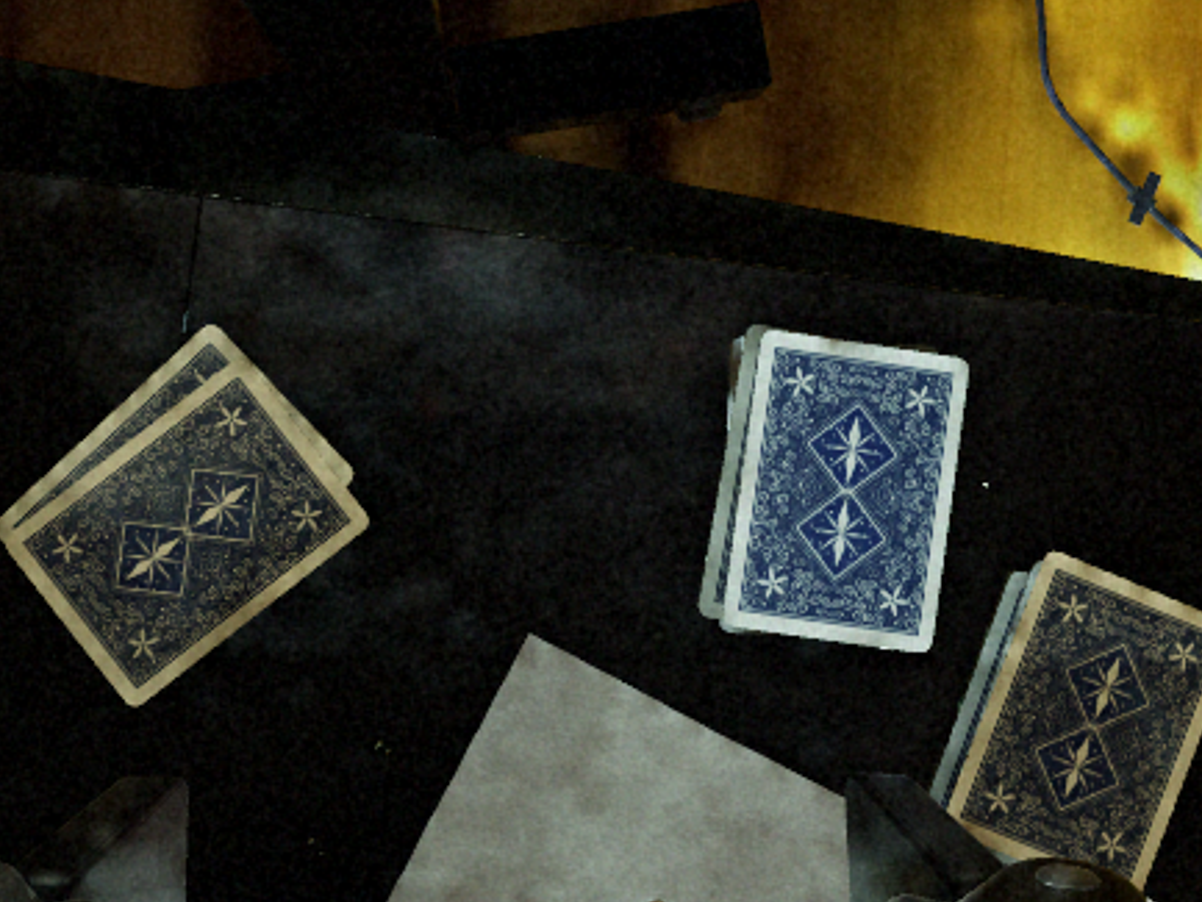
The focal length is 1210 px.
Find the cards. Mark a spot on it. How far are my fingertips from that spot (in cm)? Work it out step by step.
Where the fingertips would meet: pixel (520, 824), depth: about 15.7 cm
Cards: pixel (148, 575), depth: about 35.7 cm
Ahead = object depth - fingertip depth = 35.7 - 15.7 = 20.0 cm
Right of the fingertips: about -11.5 cm
Down from the fingertips: about 0.8 cm
Straight-line distance = sqrt(ahead^2 + right^2 + down^2) = sqrt(20.0^2 + (-11.5)^2 + 0.8^2) = 23.1 cm
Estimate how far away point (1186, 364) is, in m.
0.37
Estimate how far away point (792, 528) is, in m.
0.36
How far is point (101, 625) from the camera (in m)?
0.36
